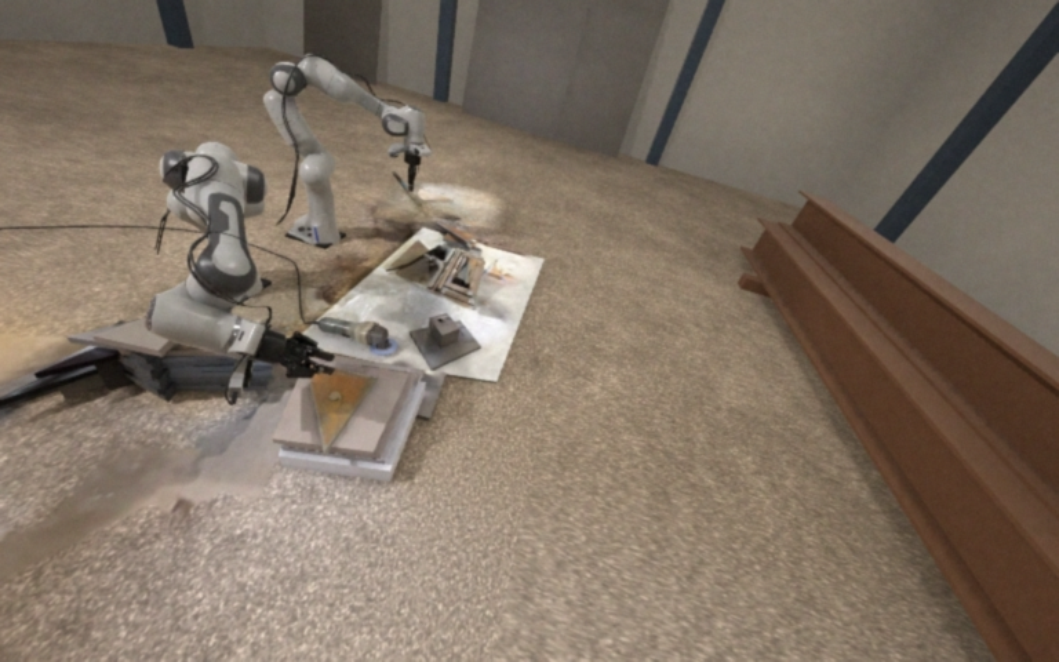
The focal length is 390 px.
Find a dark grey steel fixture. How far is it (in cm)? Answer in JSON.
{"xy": [448, 334], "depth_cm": 143.9}
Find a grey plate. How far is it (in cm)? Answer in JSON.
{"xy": [357, 433], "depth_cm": 99.8}
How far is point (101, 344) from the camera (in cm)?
97.0
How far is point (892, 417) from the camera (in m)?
1.509
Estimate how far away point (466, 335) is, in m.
1.546
